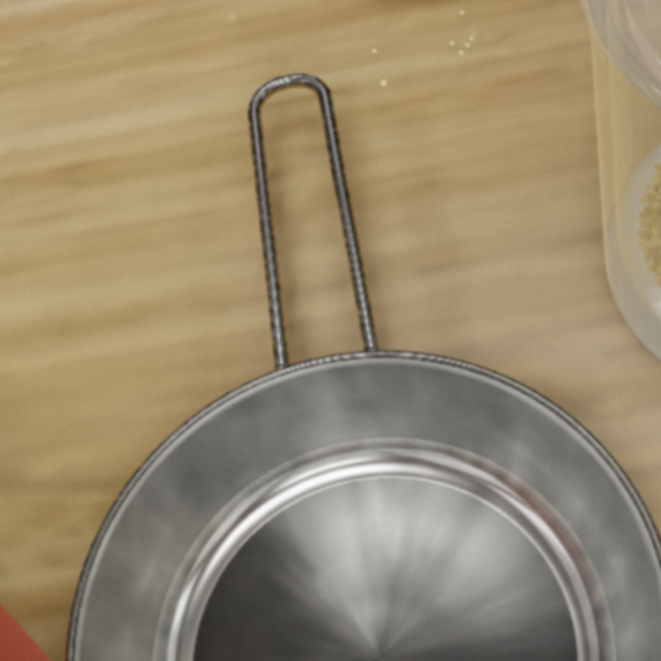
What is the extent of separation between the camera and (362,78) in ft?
1.175

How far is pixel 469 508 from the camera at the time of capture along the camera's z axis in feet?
0.964

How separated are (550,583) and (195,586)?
7.8cm

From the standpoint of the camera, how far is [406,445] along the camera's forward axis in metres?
0.300

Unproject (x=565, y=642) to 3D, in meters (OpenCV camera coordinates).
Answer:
(0.048, 0.065, 0.276)

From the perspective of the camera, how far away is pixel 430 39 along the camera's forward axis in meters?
0.360

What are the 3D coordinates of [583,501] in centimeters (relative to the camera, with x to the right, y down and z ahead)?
(5.2, 3.5, 27.6)

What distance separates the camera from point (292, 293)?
330 mm

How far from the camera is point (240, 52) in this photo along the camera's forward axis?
371mm

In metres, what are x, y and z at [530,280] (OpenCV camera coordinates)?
(0.048, -0.012, 0.319)

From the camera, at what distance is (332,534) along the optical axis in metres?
0.297

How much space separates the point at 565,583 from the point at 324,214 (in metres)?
0.113

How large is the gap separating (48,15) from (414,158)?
4.90 inches

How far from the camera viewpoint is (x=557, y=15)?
35.6cm

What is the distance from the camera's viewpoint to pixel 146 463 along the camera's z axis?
0.936 ft
